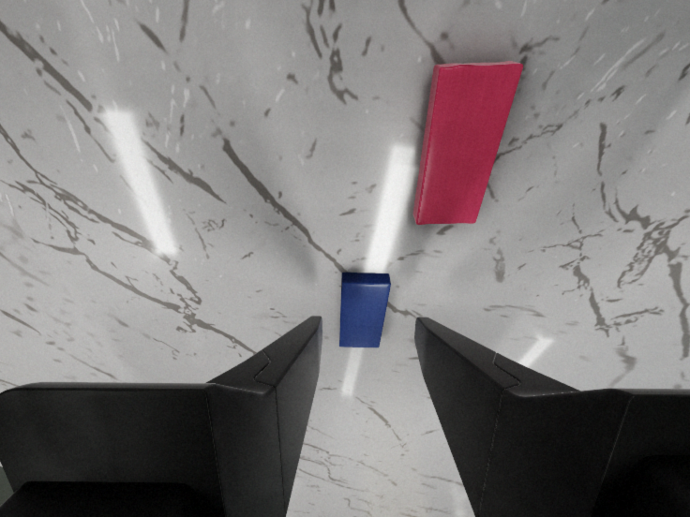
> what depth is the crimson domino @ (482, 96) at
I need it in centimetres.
That's 7.1 centimeters.
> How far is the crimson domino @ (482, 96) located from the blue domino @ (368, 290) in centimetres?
The distance is about 7.3 centimeters.
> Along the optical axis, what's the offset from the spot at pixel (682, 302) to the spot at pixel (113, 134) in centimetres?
About -4.2 centimeters.
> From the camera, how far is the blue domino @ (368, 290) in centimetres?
Estimated at 11.3 centimeters.
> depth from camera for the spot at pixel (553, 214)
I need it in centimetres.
9.8 centimeters or so.
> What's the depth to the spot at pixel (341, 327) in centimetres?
I'd say 12.8 centimeters.
